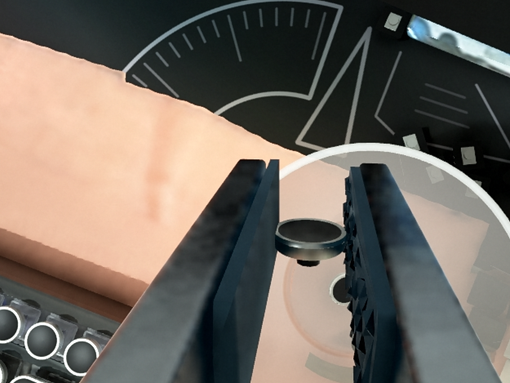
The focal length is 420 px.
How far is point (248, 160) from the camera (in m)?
0.091
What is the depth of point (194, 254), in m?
0.054
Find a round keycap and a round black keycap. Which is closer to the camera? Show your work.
Round keycap: at (312, 243), depth ≈ 8.5 cm
Round black keycap: at (9, 317), depth ≈ 19.0 cm
Comparison: 8.5 < 19.0
Answer: round keycap
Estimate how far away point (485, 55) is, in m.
0.222
